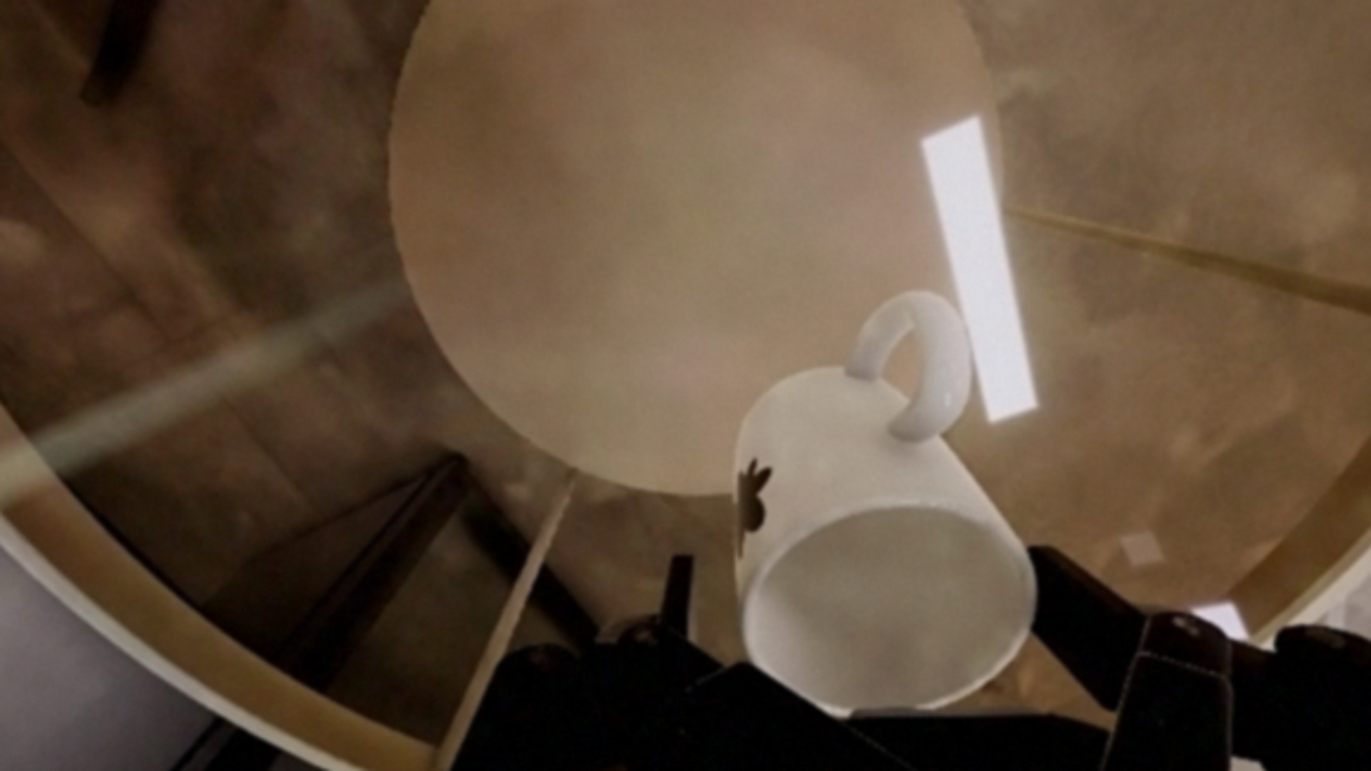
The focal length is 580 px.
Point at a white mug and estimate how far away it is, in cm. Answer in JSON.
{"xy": [836, 596], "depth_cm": 19.0}
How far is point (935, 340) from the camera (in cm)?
13.1
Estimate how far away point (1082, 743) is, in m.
0.081
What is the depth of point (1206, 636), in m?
0.101
